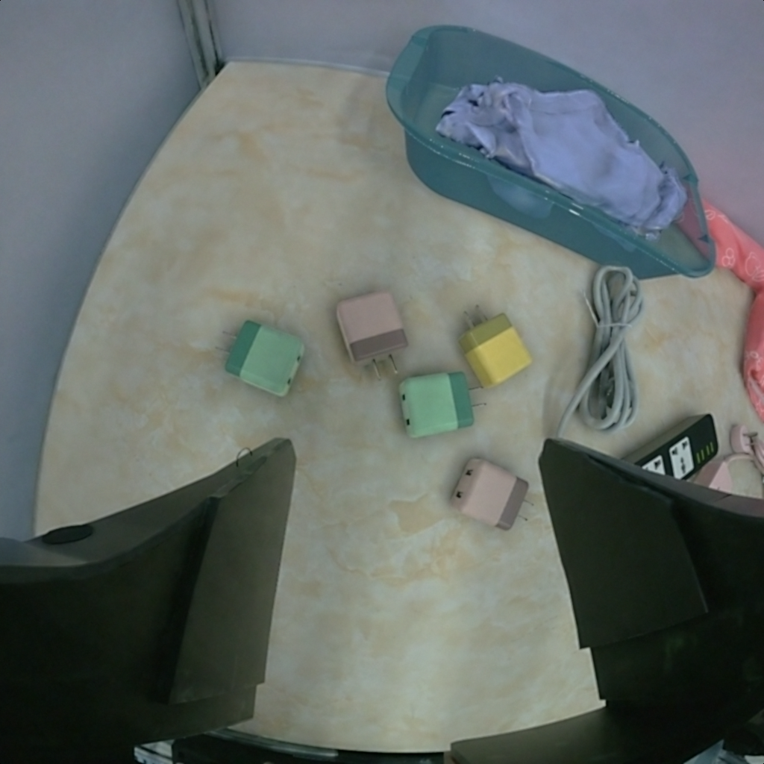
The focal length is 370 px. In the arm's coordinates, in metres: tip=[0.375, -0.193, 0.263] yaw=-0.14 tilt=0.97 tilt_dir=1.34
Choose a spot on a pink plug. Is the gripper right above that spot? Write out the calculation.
Pink plug: pixel (376, 340)
Where the gripper would land: (366, 443)
Gap right in the picture ≈ 0.004 m
Gap up in the picture ≈ 0.071 m
Picture right, in the arm's axes = (cos(yaw), sin(yaw)) = (cos(-0.14), sin(-0.14)) = (0.990, -0.140)
Picture up, in the arm's axes = (-sin(yaw), cos(yaw)) = (0.140, 0.990)
Move = gap right × picture right + gap up × picture up = 0.004 × (0.990, -0.140) + 0.071 × (0.140, 0.990) = (0.014, 0.070) m
Goal = tip + move = (0.375, -0.193) + (0.014, 0.070) = (0.389, -0.123) m
Length of the move = √(0.014² + 0.070²) = 0.071 m
Lined up (within 0.02 m)? 0.071 ≥ 0.02, so no
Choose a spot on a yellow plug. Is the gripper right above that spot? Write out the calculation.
Yellow plug: pixel (492, 341)
Where the gripper would land: (366, 443)
Gap right in the picture ≈ 0.092 m
Gap up in the picture ≈ 0.075 m
Picture right, in the arm's axes = (cos(yaw), sin(yaw)) = (cos(-0.14), sin(-0.14)) = (0.990, -0.140)
Picture up, in the arm's axes = (-sin(yaw), cos(yaw)) = (0.140, 0.990)
Move = gap right × picture right + gap up × picture up = 0.092 × (0.990, -0.140) + 0.075 × (0.140, 0.990) = (0.102, 0.061) m
Goal = tip + move = (0.375, -0.193) + (0.102, 0.061) = (0.477, -0.132) m
Length of the move = √(0.102² + 0.061²) = 0.119 m
Lined up (within 0.02 m)? 0.119 ≥ 0.02, so no
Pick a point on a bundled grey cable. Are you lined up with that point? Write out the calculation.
Bundled grey cable: pixel (611, 394)
Where the gripper would land: (366, 443)
Gap right in the picture ≈ 0.216 m
Gap up in the picture ≈ 0.037 m
Picture right, in the arm's axes = (cos(yaw), sin(yaw)) = (cos(-0.14), sin(-0.14)) = (0.990, -0.140)
Picture up, in the arm's axes = (-sin(yaw), cos(yaw)) = (0.140, 0.990)
Move = gap right × picture right + gap up × picture up = 0.216 × (0.990, -0.140) + 0.037 × (0.140, 0.990) = (0.219, 0.006) m
Goal = tip + move = (0.375, -0.193) + (0.219, 0.006) = (0.594, -0.187) m
Length of the move = √(0.219² + 0.006²) = 0.219 m
Lined up (within 0.02 m)? 0.219 ≥ 0.02, so no
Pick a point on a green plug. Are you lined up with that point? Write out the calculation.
Green plug: pixel (441, 399)
Where the gripper would land: (366, 443)
Gap right in the picture ≈ 0.049 m
Gap up in the picture ≈ 0.030 m
Picture right, in the arm's axes = (cos(yaw), sin(yaw)) = (cos(-0.14), sin(-0.14)) = (0.990, -0.140)
Picture up, in the arm's axes = (-sin(yaw), cos(yaw)) = (0.140, 0.990)
Move = gap right × picture right + gap up × picture up = 0.049 × (0.990, -0.140) + 0.030 × (0.140, 0.990) = (0.053, 0.023) m
Goal = tip + move = (0.375, -0.193) + (0.053, 0.023) = (0.428, -0.170) m
Length of the move = √(0.053² + 0.023²) = 0.058 m
Lined up (within 0.02 m)? 0.058 ≥ 0.02, so no
